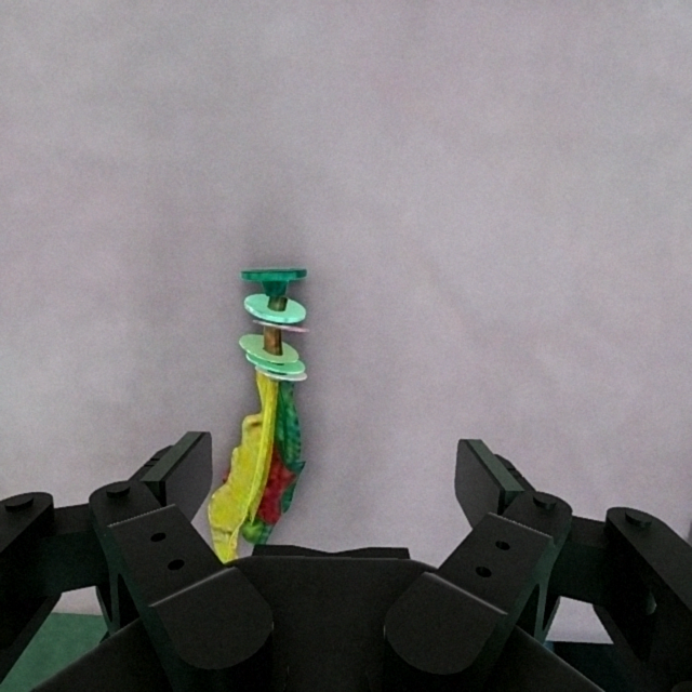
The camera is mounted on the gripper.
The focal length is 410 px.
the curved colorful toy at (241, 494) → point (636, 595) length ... 8.3 in
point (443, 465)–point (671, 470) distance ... 6.2 in
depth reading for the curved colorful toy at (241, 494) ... 9.9 in
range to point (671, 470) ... 11.1 in
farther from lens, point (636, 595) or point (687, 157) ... point (687, 157)
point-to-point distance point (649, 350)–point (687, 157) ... 4.7 in
